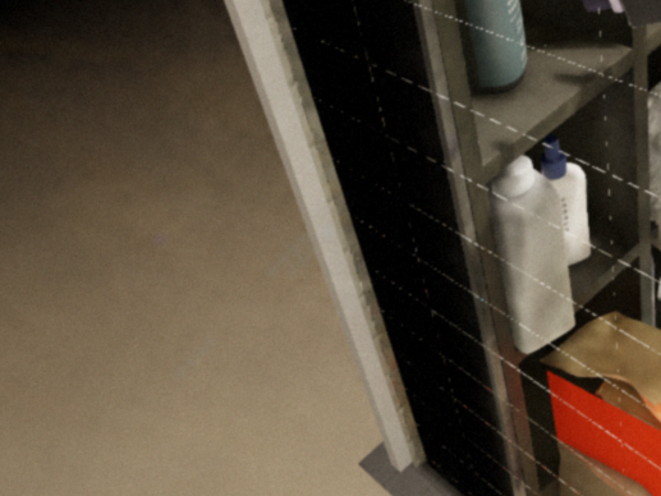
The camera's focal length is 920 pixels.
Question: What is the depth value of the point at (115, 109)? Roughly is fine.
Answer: 2.3 m

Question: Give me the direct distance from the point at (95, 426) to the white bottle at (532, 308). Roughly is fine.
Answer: 1.0 m

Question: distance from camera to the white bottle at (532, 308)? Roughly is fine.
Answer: 0.9 m

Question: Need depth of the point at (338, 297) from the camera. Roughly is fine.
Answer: 1.0 m

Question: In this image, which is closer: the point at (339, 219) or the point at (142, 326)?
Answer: the point at (339, 219)

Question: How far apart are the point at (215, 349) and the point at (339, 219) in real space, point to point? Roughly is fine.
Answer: 0.7 m

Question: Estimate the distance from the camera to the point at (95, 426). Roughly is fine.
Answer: 1.6 m

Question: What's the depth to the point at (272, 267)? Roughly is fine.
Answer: 1.7 m

